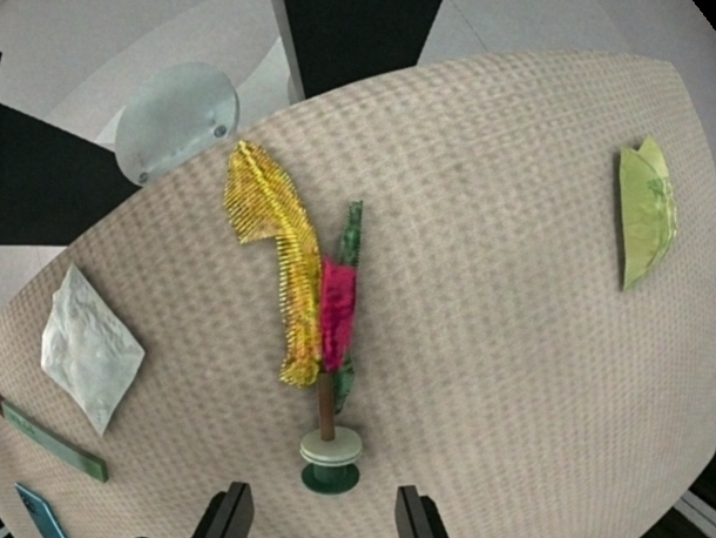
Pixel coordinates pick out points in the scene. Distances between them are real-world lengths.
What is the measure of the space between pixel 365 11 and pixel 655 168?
262mm

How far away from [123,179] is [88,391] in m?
0.48

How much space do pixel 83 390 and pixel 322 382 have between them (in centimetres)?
17.6

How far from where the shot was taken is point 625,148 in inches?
6.57

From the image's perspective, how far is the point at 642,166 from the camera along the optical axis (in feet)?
0.52

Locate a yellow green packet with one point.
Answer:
[640, 219]

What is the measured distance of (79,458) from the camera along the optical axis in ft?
0.50

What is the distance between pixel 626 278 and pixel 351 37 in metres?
0.31

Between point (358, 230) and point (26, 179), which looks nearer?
point (358, 230)

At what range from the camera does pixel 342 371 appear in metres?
0.16

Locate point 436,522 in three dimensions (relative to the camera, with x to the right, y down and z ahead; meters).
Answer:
(0.031, 0.092, 0.088)

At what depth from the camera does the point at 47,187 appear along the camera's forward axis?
0.863 feet

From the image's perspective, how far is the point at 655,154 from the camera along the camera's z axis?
6.20 inches

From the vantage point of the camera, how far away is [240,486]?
0.10 metres

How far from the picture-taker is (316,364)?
0.15 metres

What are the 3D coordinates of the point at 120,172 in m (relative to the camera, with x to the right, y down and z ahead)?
(-0.440, -0.192, 0.455)

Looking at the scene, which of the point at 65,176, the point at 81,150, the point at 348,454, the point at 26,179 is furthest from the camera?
the point at 81,150

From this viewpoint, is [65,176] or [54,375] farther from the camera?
[65,176]

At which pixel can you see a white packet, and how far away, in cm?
(80,336), 14.9 cm
